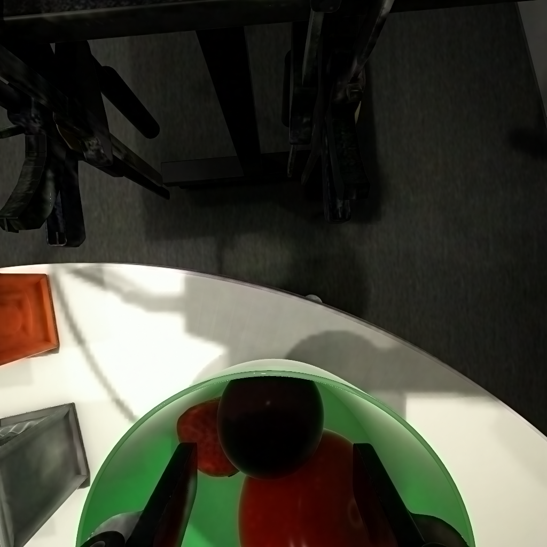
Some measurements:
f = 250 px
What's the sideways correction so the jaws line up with point (22,312)?
1. 16.1 cm to the left 2. 16.1 cm to the right
Answer: 1. 16.1 cm to the left
up or down, gripper frame, gripper line to point (22,312), how far
1. 4.8 cm down 2. 4.8 cm up
Answer: 2. 4.8 cm up
How far must you still advance to be level with point (22,312)?
1. 2.6 cm 2. 5.8 cm
Answer: 2. 5.8 cm
